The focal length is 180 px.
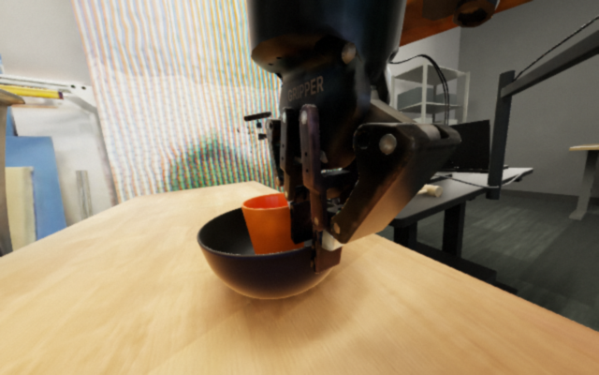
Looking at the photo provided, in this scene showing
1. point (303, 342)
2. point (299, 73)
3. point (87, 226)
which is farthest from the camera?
point (87, 226)

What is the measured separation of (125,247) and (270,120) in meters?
0.38

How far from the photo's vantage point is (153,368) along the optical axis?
12.5 centimetres

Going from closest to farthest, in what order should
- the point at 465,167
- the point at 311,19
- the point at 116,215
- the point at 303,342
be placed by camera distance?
the point at 311,19 → the point at 303,342 → the point at 116,215 → the point at 465,167

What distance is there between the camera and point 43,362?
0.446 ft

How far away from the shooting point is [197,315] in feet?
0.55

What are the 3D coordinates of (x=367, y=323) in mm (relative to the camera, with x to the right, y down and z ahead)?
(55, 111, 145)

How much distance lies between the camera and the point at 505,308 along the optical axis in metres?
0.15

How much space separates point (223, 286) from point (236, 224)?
0.08 m

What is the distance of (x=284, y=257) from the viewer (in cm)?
13.6

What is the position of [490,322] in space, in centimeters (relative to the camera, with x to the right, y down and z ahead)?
(14.8, 10.4, 13.8)

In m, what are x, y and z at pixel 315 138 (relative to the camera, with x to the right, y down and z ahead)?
(0.008, -0.024, 0.088)

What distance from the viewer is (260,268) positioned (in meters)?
0.14

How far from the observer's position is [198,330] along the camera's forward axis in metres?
0.15

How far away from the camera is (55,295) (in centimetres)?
21.0

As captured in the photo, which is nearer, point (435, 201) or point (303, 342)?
point (303, 342)

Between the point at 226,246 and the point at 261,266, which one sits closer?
the point at 261,266

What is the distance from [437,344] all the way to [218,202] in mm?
623

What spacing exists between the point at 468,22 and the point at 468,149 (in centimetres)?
105.4

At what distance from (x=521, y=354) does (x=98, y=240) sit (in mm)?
613

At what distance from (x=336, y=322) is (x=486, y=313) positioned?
122mm

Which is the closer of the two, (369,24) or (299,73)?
(369,24)

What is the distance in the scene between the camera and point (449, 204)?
0.48m
